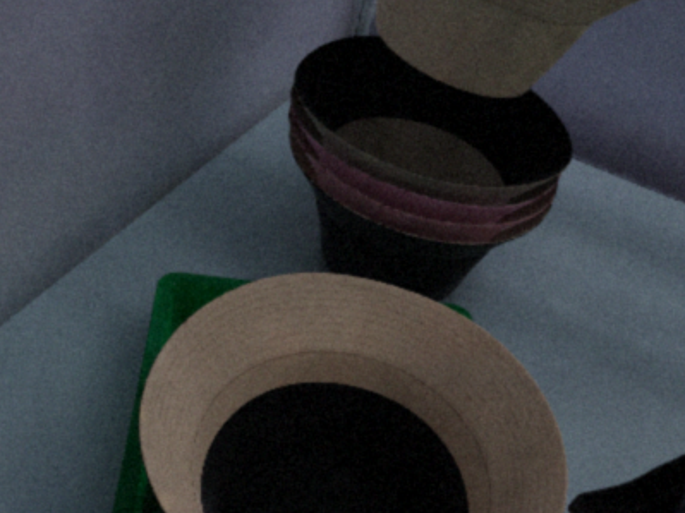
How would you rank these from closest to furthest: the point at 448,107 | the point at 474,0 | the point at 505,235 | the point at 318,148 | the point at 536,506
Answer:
the point at 536,506, the point at 474,0, the point at 318,148, the point at 505,235, the point at 448,107

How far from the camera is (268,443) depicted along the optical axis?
56.1cm

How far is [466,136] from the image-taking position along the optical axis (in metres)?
0.770

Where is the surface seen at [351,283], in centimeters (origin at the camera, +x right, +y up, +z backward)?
(0.6, -1.9, -54.7)

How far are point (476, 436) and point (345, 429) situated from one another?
0.343ft

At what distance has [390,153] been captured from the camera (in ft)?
2.598

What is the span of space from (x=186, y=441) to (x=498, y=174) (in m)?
0.408

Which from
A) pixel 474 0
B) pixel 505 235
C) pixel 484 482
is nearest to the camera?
pixel 484 482

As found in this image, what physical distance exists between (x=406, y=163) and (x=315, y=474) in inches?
13.82

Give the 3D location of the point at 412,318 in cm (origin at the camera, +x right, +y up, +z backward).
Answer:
(4.9, -4.3, -54.7)

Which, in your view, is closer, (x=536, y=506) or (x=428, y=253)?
(x=536, y=506)

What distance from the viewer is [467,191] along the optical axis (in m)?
0.592

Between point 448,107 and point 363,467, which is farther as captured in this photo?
point 448,107

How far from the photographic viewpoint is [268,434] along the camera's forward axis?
1.830 feet

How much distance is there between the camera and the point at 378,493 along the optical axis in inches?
22.13

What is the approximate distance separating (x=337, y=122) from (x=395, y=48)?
13.8cm

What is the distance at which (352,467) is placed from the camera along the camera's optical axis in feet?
1.885

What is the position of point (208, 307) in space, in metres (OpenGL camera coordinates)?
(-0.082, -0.032, -0.498)

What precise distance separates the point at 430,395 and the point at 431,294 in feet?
0.598

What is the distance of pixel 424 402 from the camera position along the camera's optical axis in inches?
21.45

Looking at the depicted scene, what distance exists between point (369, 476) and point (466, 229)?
199 mm

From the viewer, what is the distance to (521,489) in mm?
465

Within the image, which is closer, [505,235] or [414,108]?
[505,235]
